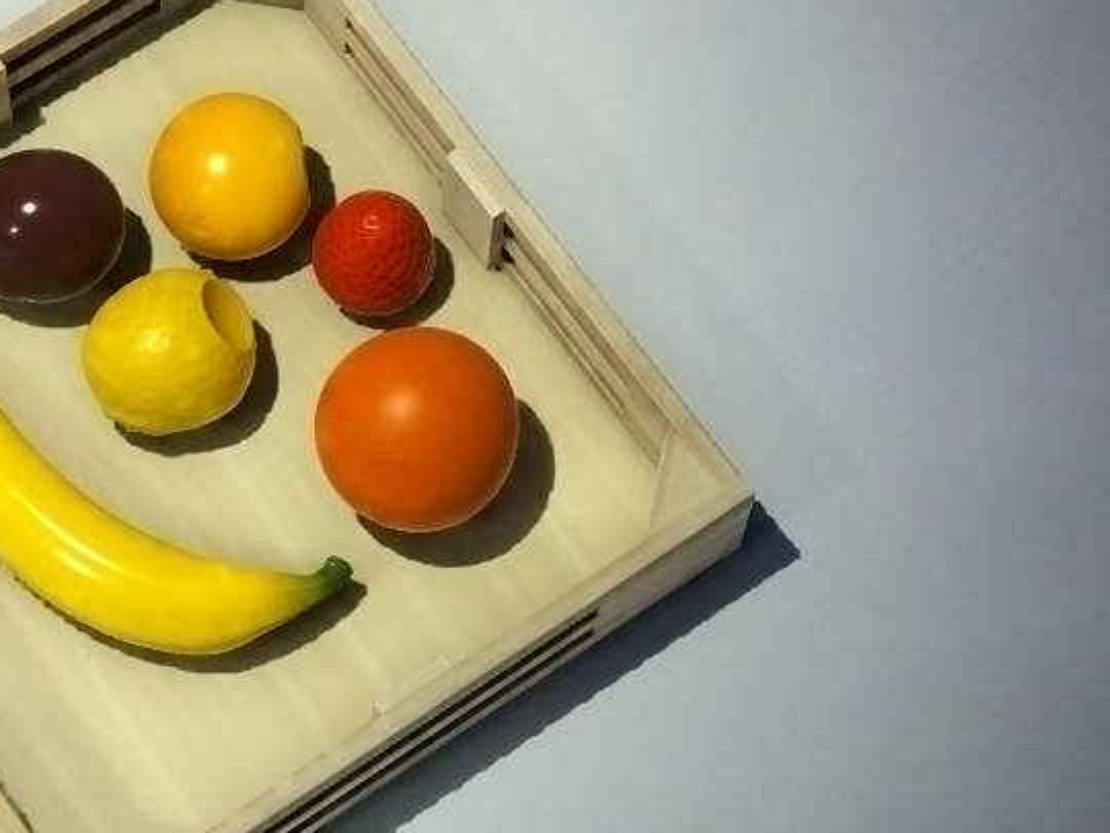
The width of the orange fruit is 0.2 feet.
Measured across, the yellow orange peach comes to 0.2 feet.
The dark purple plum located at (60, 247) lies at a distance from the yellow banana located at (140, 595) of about 0.4 feet.
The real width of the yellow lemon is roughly 0.2 feet.
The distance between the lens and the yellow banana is 4.7 feet.
